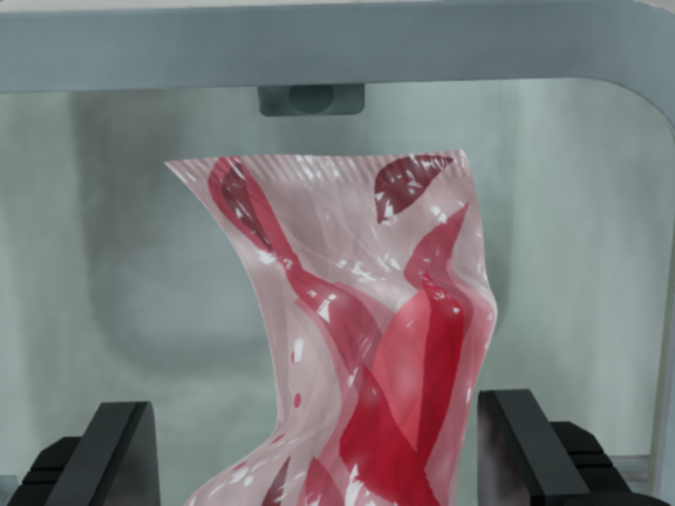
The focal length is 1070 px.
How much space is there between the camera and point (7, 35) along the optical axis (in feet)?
0.49

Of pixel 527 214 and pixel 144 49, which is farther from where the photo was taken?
pixel 527 214

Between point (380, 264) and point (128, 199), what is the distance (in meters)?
0.17

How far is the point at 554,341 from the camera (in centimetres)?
27.9

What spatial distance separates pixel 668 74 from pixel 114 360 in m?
0.22

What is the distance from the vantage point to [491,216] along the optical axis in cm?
33.1

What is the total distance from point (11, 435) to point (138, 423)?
115mm

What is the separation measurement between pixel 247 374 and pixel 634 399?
150 mm

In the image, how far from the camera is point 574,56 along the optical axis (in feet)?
0.50

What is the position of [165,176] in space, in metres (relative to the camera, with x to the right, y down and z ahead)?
(-0.052, -0.023, 0.325)

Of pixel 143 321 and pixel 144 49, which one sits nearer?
pixel 144 49

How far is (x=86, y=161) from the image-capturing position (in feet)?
1.04

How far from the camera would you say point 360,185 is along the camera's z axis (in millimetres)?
183

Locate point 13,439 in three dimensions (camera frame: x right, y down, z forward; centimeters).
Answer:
(-7.5, 4.3, 24.5)

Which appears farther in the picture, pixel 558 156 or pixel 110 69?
pixel 558 156

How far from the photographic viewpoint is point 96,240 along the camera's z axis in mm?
327

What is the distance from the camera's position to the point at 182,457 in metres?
0.29
